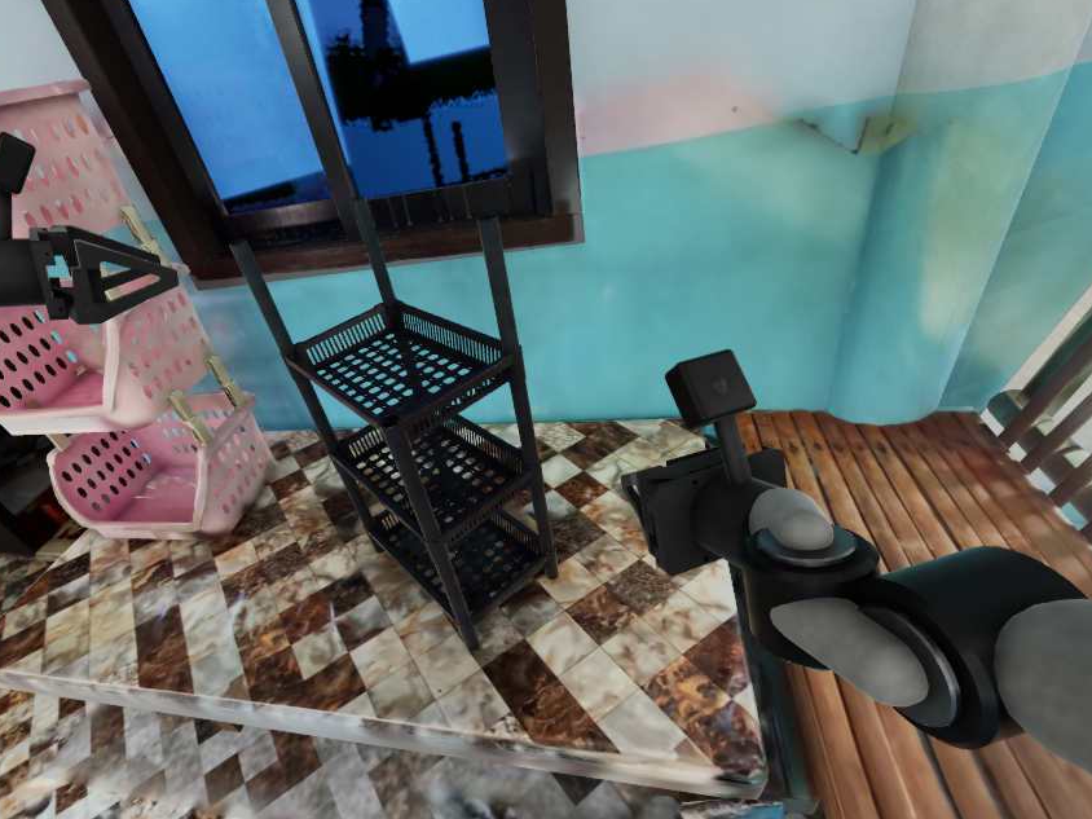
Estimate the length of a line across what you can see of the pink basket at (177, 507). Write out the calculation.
Actual span ≈ 36.4 cm
Edge pixels: (70, 516), (258, 427)
Span in the image = √((258 - 70)² + (516 - 427)²) = 208 px
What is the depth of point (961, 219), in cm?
65.8
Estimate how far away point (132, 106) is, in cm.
83.9
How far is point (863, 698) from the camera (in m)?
0.553
